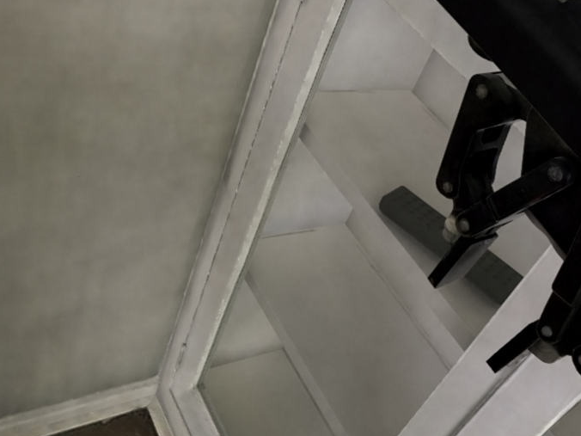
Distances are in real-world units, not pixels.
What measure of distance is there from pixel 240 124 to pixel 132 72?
192mm

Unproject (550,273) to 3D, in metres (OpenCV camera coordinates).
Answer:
(0.223, 0.047, 0.557)

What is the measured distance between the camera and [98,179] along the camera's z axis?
918 millimetres

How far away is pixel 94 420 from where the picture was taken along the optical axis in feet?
4.357

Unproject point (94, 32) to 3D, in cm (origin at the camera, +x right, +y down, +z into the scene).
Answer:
(-21.9, -20.8, 76.2)

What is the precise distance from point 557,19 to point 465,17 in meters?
0.028

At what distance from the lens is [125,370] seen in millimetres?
1295

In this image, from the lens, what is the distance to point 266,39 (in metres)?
0.883

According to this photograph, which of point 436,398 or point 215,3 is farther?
point 215,3

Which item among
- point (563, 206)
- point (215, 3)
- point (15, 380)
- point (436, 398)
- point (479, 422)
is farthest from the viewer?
point (15, 380)

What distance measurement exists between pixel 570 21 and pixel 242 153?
836 mm

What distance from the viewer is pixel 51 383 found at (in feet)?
3.961

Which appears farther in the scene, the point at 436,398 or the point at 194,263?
the point at 194,263

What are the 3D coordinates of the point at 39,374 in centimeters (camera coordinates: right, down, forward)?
(-43.9, 27.4, 117.0)

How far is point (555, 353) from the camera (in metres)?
0.275

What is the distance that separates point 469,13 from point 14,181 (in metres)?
0.790

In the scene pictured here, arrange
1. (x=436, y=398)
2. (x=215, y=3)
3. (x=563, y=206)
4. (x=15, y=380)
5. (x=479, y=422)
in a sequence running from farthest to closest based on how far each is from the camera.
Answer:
(x=15, y=380)
(x=215, y=3)
(x=436, y=398)
(x=479, y=422)
(x=563, y=206)

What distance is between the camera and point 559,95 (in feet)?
0.492

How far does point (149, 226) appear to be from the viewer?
1.035m

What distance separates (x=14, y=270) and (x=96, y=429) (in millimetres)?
497

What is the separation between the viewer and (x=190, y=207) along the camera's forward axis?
105.0cm

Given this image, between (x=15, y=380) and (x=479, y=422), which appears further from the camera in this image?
(x=15, y=380)

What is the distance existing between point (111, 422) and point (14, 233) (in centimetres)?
58.0
